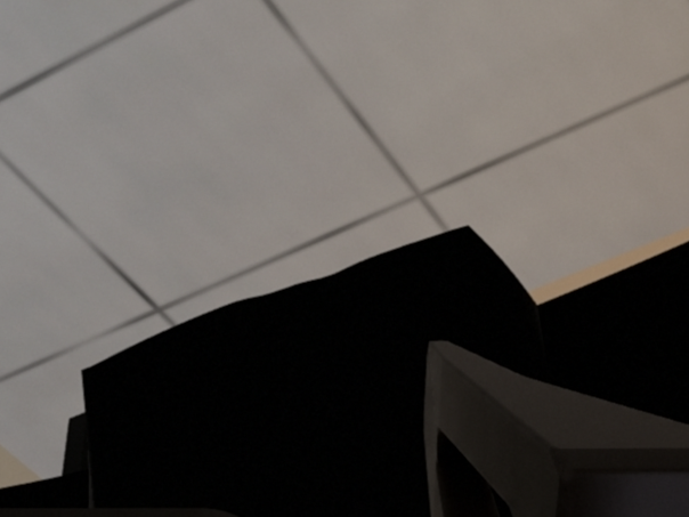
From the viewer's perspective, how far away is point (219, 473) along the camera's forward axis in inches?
24.71

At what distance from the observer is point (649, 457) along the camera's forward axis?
5.20 inches

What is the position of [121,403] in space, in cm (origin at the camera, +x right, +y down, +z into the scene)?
(-10.0, 6.5, 66.7)

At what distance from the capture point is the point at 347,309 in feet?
2.075

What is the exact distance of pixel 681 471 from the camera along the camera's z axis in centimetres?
13.0

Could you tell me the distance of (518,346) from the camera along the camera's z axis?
24.45 inches

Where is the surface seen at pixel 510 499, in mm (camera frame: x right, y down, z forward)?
(17, 24, 151)

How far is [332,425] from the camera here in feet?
2.009

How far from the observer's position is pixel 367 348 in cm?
62.1

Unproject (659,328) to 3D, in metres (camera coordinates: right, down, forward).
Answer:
(0.127, 0.028, 0.612)

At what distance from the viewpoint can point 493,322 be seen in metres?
0.616

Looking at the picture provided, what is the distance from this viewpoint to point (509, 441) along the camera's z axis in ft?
0.494
